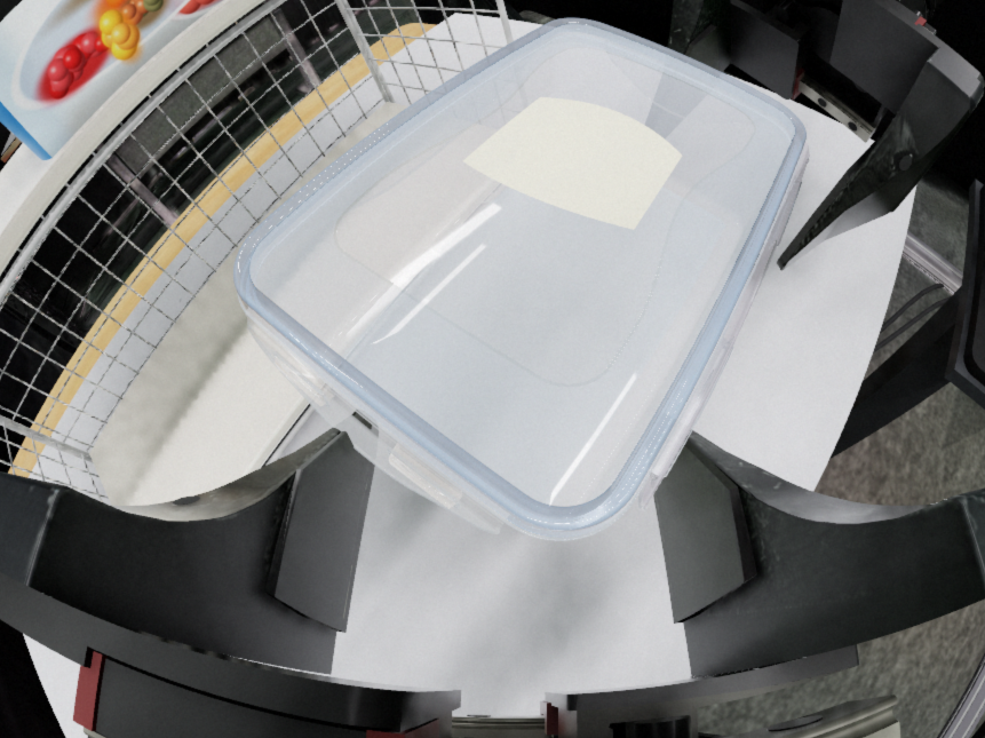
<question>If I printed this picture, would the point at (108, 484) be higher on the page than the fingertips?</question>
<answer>Nope</answer>
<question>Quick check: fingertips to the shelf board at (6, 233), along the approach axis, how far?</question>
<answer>~9 mm</answer>
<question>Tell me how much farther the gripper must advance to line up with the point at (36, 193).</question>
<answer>~22 mm</answer>
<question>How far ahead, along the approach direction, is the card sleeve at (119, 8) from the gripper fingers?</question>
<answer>~65 mm</answer>
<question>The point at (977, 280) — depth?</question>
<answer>~202 mm</answer>
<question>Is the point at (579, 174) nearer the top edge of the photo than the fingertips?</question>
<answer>Yep</answer>
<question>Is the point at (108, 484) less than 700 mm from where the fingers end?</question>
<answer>Yep</answer>
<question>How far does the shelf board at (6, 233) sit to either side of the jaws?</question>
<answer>161 mm left</answer>
